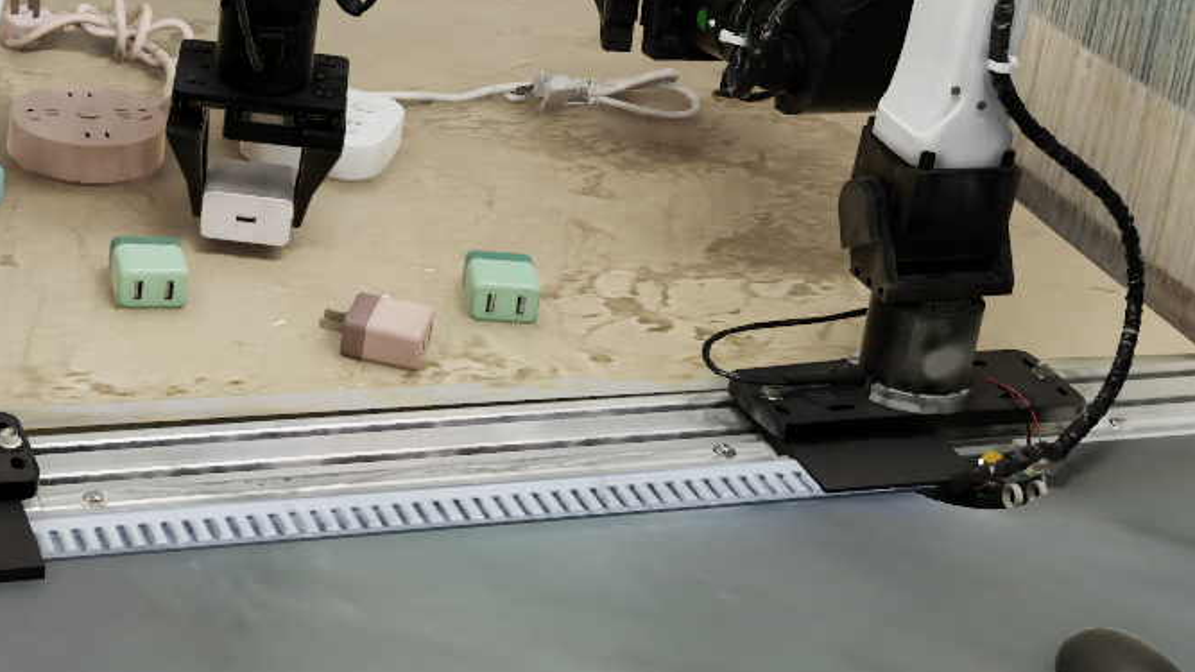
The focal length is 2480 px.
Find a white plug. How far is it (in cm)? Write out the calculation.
Location: (242, 185)
Edges: (202, 196), (291, 206)
Size in pixels = √((291 - 202)² + (206 - 196)²) = 90 px
Actual size ≈ 5.4 cm
Distance from the camera = focal length · actual size / size in pixels = 2480 · 5.4 / 90 = 148.8 cm
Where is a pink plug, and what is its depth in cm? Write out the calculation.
Location: (377, 323)
Edges: (324, 318), (431, 341)
Size in pixels = √((431 - 324)² + (341 - 318)²) = 109 px
Actual size ≈ 6.2 cm
Distance from the camera = focal length · actual size / size in pixels = 2480 · 6.2 / 109 = 141.1 cm
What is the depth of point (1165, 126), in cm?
167.4
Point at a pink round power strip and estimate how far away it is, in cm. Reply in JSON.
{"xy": [92, 122], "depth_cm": 158.8}
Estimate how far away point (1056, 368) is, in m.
1.519
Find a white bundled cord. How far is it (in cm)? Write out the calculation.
Location: (572, 86)
Edges: (502, 94), (695, 94)
Size in pixels = 695 - 502 = 193 px
Actual size ≈ 14.5 cm
Distance from the camera = focal length · actual size / size in pixels = 2480 · 14.5 / 193 = 186.3 cm
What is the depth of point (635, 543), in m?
1.248
